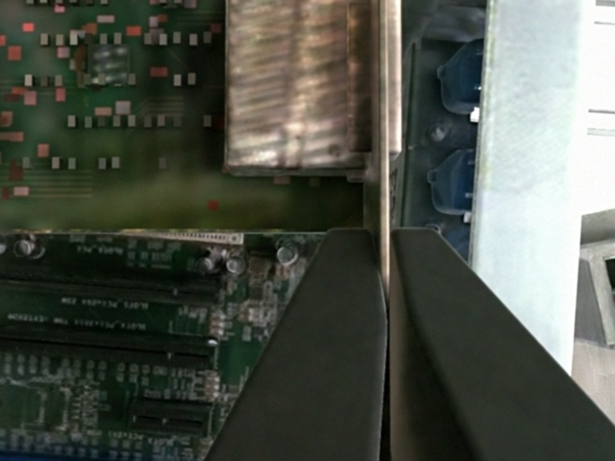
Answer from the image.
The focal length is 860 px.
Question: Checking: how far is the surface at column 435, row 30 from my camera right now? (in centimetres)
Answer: 16.8

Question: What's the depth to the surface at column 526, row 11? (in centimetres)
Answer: 13.0

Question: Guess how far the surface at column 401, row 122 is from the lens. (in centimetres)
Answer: 8.1

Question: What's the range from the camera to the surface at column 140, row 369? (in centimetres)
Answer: 27.5

